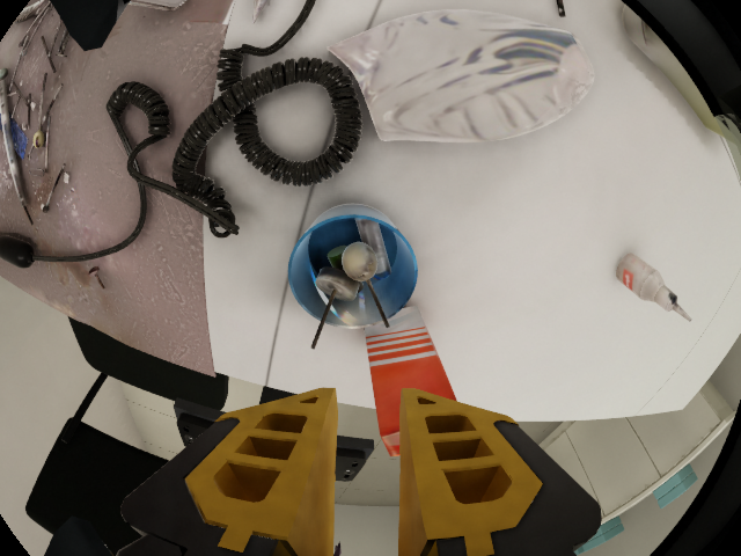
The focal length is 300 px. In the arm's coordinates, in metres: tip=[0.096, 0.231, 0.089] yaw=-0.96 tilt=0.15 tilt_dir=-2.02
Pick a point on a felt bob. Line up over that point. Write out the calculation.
Felt bob: pixel (354, 256)
Where the gripper would land: (361, 281)
Error right in the image ≈ -0.003 m
Error up in the image ≈ 0.015 m
Image right, in the arm's axes = (cos(yaw), sin(yaw)) = (cos(-0.96), sin(-0.96)) = (0.574, -0.819)
Image up, in the arm's axes = (-sin(yaw), cos(yaw)) = (0.819, 0.574)
Move = error right * image right + error up * image up = -0.003 * (0.574, -0.819) + 0.015 * (0.819, 0.574) = (0.011, 0.011) m
Goal = tip + move = (0.096, 0.231) + (0.011, 0.011) = (0.107, 0.242) m
Distance to move = sqrt(0.011^2 + 0.011^2) = 0.016 m
Lined up before moving (within 0.02 m)? 0.016 < 0.02, so yes
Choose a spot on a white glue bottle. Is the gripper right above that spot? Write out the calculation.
White glue bottle: pixel (638, 283)
Where the gripper would land: (361, 281)
Error right in the image ≈ 0.208 m
Error up in the image ≈ -0.009 m
Image right, in the arm's axes = (cos(yaw), sin(yaw)) = (cos(-0.96), sin(-0.96)) = (0.574, -0.819)
Image up, in the arm's axes = (-sin(yaw), cos(yaw)) = (0.819, 0.574)
Move = error right * image right + error up * image up = 0.208 * (0.574, -0.819) + (-0.009) * (0.819, 0.574) = (0.112, -0.176) m
Goal = tip + move = (0.096, 0.231) + (0.112, -0.176) = (0.208, 0.055) m
Distance to move = sqrt(0.112^2 + (-0.176)^2) = 0.209 m
Lined up (within 0.02 m)? 0.209 >= 0.02, so no
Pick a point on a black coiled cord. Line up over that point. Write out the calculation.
Black coiled cord: pixel (240, 93)
Where the gripper would land: (361, 281)
Error right in the image ≈ -0.052 m
Error up in the image ≈ 0.095 m
Image right, in the arm's axes = (cos(yaw), sin(yaw)) = (cos(-0.96), sin(-0.96)) = (0.574, -0.819)
Image up, in the arm's axes = (-sin(yaw), cos(yaw)) = (0.819, 0.574)
Move = error right * image right + error up * image up = -0.052 * (0.574, -0.819) + 0.095 * (0.819, 0.574) = (0.048, 0.097) m
Goal = tip + move = (0.096, 0.231) + (0.048, 0.097) = (0.144, 0.328) m
Distance to move = sqrt(0.048^2 + 0.097^2) = 0.108 m
Lined up before moving (within 0.02 m)? 0.108 >= 0.02, so no
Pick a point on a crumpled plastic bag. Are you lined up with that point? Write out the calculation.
Crumpled plastic bag: pixel (466, 51)
Where the gripper would land: (361, 281)
Error right in the image ≈ 0.047 m
Error up in the image ≈ 0.112 m
Image right, in the arm's axes = (cos(yaw), sin(yaw)) = (cos(-0.96), sin(-0.96)) = (0.574, -0.819)
Image up, in the arm's axes = (-sin(yaw), cos(yaw)) = (0.819, 0.574)
Move = error right * image right + error up * image up = 0.047 * (0.574, -0.819) + 0.112 * (0.819, 0.574) = (0.119, 0.026) m
Goal = tip + move = (0.096, 0.231) + (0.119, 0.026) = (0.215, 0.257) m
Distance to move = sqrt(0.119^2 + 0.026^2) = 0.122 m
Lined up (within 0.02 m)? 0.122 >= 0.02, so no
